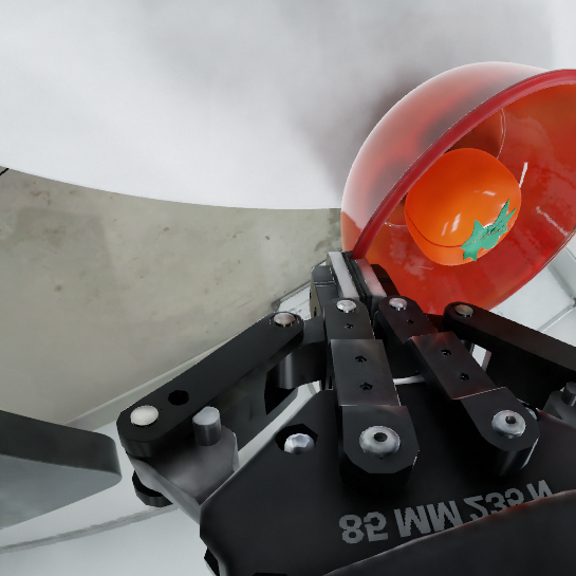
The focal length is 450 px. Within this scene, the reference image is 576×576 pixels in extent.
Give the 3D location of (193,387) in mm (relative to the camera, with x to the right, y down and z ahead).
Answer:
(-20, 22, 96)

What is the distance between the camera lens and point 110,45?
13.3 centimetres

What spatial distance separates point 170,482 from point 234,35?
0.148 meters

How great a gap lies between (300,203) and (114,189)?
0.096 m

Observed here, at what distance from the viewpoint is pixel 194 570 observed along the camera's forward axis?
1394 millimetres

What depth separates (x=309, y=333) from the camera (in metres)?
0.125

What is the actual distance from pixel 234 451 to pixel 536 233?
0.223m

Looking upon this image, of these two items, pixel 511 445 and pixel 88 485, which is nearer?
pixel 511 445

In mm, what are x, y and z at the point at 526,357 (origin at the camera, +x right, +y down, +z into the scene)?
(61, 20, 106)

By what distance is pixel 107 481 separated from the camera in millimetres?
189

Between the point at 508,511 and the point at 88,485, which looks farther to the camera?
the point at 88,485

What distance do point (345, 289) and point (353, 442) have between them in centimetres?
7.1

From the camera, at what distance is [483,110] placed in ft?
0.401

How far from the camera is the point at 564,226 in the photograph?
22.4cm

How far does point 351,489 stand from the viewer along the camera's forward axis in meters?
0.075

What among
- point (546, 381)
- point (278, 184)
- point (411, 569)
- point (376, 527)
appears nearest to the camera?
point (411, 569)

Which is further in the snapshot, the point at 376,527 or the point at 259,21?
the point at 259,21

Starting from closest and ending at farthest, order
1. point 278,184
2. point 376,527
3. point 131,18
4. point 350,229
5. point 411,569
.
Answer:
point 411,569 < point 376,527 < point 131,18 < point 350,229 < point 278,184

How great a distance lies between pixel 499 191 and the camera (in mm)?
184

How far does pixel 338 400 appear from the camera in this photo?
87mm

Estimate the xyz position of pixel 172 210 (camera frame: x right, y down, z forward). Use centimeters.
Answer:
(-30.4, -20.1, 115.6)

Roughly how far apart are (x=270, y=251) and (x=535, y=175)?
1228 mm
